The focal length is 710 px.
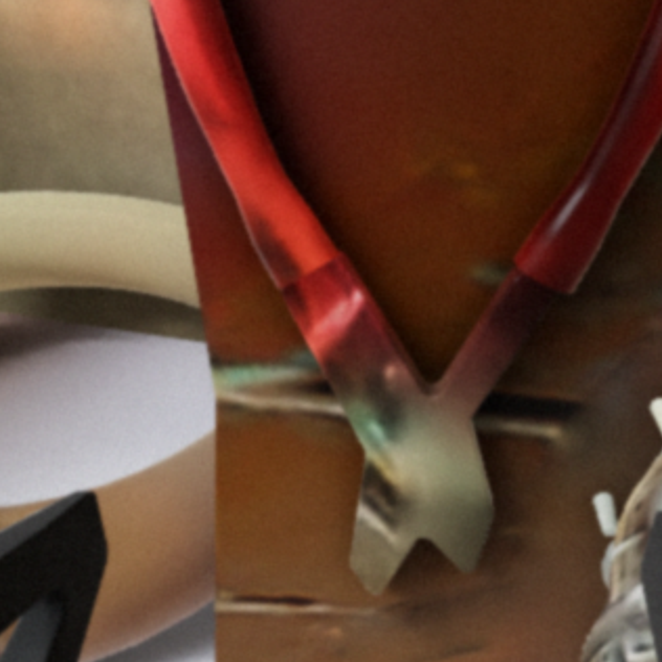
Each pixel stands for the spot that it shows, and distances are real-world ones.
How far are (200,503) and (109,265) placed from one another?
1.268 feet

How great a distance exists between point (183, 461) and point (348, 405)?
0.768ft

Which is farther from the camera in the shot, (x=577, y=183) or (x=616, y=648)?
(x=616, y=648)

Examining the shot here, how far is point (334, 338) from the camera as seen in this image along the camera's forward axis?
20.0 centimetres

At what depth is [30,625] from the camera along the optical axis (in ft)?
0.337

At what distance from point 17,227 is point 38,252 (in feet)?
0.092

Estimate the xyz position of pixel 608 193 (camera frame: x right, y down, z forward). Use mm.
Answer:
(69, -34, 171)

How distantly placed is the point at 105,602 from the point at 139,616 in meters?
0.023

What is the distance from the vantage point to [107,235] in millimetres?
709

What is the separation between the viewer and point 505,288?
190 millimetres

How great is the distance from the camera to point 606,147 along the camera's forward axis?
0.168 m

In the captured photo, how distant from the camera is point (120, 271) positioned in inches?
28.42

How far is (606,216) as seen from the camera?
0.174 metres

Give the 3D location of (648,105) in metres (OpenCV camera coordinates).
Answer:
(0.074, -0.052, 0.162)

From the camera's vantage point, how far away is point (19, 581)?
3.61 inches
